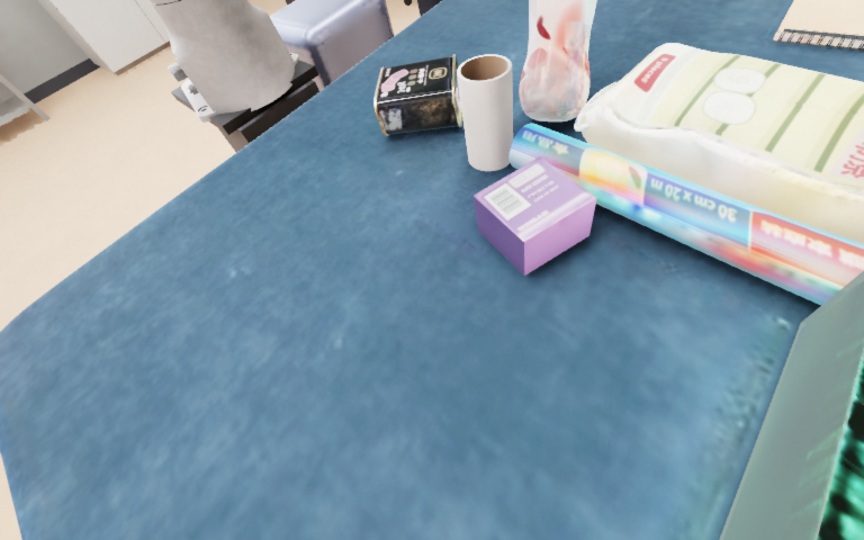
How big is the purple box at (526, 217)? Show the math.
Real span ≈ 8.5 cm
Opposite edges: (489, 241), (580, 185)
Span in the image = √((580 − 489)² + (241 − 185)²) = 107 px
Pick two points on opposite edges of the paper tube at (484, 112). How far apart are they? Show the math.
Real span ≈ 4.6 cm
Opposite edges: (462, 114), (512, 111)
Span in the image = √((512 − 462)² + (114 − 111)²) = 50 px
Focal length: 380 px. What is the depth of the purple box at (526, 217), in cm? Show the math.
Distance from the camera = focal length × real span / span in the image = 380 × 8.5 / 107 = 30.2 cm
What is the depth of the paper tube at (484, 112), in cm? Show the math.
Distance from the camera = focal length × real span / span in the image = 380 × 4.6 / 50 = 35.0 cm
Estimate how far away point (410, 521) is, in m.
0.230
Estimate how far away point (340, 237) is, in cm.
37.9
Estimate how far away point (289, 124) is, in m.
0.525
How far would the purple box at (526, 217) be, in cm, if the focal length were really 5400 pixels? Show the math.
Distance from the camera = focal length × real span / span in the image = 5400 × 8.5 / 107 = 429.0 cm
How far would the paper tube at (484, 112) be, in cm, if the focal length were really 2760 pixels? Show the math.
Distance from the camera = focal length × real span / span in the image = 2760 × 4.6 / 50 = 253.9 cm
